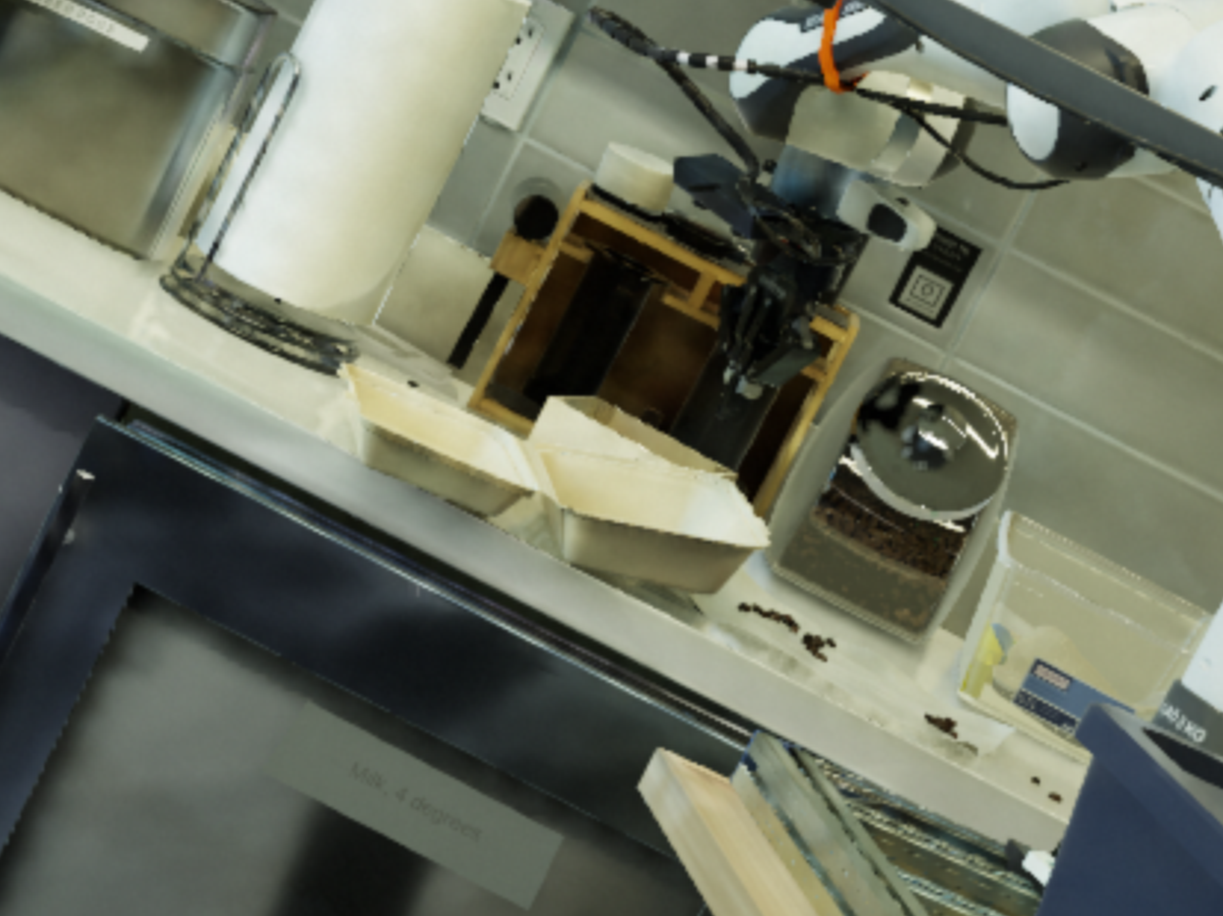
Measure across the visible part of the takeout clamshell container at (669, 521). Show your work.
Actual size ≈ 28.8 cm
Edge pixels: (351, 430), (752, 552)
Size in the image = √((752 − 351)² + (552 − 430)²) = 419 px
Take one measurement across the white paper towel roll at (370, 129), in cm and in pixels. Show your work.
Actual size ≈ 13.4 cm
Edge pixels: (295, 92), (451, 170)
Size in the image = √((451 − 295)² + (170 − 92)²) = 174 px
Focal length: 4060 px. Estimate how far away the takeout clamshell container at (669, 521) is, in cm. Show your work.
Depth = focal length × actual size ÷ size in the image = 4060 × 28.8 ÷ 419 = 279.1 cm
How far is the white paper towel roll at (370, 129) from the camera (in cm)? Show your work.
Depth = focal length × actual size ÷ size in the image = 4060 × 13.4 ÷ 174 = 312.7 cm
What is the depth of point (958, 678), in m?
3.18
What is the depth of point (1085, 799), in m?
2.04
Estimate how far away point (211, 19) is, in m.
3.13
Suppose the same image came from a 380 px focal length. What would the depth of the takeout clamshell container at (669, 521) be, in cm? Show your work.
Depth = focal length × actual size ÷ size in the image = 380 × 28.8 ÷ 419 = 26.1 cm
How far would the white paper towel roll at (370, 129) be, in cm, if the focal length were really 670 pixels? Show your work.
Depth = focal length × actual size ÷ size in the image = 670 × 13.4 ÷ 174 = 51.6 cm
